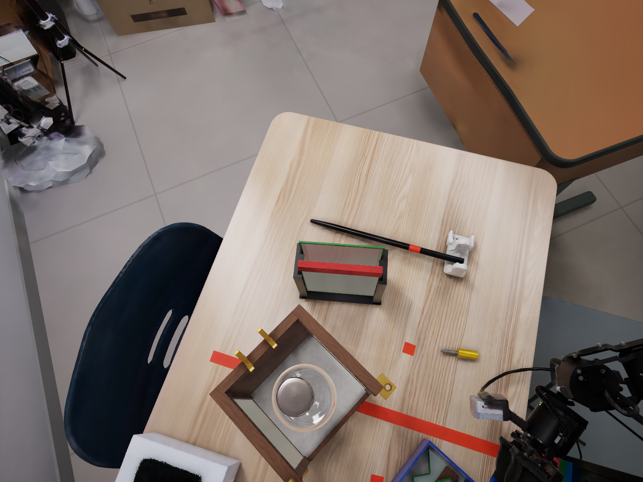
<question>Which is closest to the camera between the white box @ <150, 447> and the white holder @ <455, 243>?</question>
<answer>The white box.</answer>
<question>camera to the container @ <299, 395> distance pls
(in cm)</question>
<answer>52.6cm.</answer>
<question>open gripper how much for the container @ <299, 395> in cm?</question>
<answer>4.7cm.</answer>
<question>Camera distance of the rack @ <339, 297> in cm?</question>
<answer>77.8cm.</answer>
